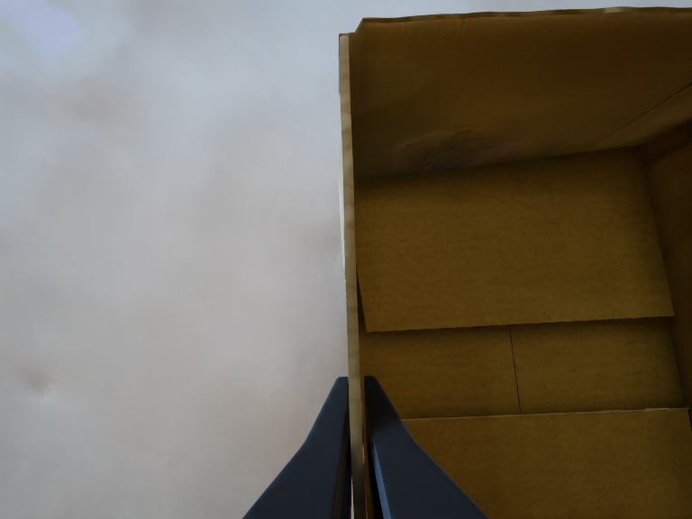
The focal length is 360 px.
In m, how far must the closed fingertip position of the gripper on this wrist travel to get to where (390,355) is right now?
0.056

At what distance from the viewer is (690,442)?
0.482 ft

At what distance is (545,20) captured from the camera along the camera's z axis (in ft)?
0.292

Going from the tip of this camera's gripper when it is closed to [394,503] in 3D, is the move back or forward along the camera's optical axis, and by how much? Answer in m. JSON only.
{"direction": "back", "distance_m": 0.053}

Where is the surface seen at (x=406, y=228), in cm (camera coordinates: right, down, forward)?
(2.8, -1.4, 16.4)

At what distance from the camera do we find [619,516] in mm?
143

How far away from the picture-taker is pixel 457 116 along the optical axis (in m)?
0.126

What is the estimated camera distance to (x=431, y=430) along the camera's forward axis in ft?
0.496

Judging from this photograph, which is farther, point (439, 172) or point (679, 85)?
point (439, 172)

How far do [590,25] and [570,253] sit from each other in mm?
95

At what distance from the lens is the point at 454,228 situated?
0.535ft

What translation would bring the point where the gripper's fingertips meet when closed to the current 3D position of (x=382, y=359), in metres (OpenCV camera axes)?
(0.013, 0.005, 0.053)

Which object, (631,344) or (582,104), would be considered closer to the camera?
(582,104)

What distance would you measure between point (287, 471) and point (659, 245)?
180 mm

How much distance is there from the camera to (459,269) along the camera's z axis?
15.8cm

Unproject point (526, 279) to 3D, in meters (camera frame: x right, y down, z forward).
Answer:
(0.078, 0.009, 0.156)

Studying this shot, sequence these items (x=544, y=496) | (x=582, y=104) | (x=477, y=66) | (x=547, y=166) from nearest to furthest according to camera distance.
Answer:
(x=477, y=66)
(x=582, y=104)
(x=544, y=496)
(x=547, y=166)

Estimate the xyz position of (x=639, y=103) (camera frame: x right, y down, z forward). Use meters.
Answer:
(0.102, -0.054, 0.125)

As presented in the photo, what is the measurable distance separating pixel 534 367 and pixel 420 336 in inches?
2.00

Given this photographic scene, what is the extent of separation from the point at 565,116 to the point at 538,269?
0.204ft

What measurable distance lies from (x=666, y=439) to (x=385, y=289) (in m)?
0.130

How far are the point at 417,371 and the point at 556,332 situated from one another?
0.210 ft

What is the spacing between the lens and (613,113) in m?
0.131

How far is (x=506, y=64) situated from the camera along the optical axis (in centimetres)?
10.3

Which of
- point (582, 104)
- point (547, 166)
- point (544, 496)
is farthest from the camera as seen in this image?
point (547, 166)

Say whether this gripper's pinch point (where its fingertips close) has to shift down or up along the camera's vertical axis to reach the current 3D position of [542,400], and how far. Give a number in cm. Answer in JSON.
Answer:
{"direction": "down", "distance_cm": 2.1}

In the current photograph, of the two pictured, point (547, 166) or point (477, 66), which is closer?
point (477, 66)
